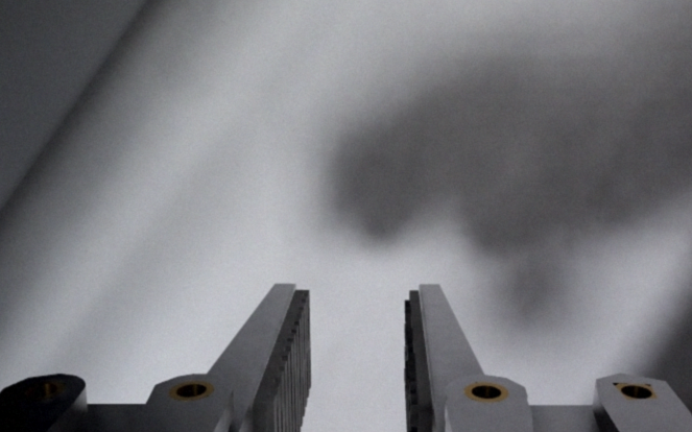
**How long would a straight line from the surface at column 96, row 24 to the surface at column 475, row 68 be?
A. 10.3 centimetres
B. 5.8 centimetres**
A

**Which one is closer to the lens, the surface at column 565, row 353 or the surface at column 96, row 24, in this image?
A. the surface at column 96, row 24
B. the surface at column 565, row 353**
A

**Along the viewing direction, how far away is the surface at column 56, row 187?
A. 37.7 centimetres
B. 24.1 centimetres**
B

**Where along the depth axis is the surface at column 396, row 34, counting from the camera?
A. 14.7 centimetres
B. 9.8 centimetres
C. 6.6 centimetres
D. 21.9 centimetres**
D

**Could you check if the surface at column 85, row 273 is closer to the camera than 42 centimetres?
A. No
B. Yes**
B

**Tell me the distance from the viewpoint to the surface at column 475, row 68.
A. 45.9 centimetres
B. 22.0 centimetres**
B

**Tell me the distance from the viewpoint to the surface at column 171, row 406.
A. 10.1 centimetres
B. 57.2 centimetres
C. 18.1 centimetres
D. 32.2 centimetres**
A

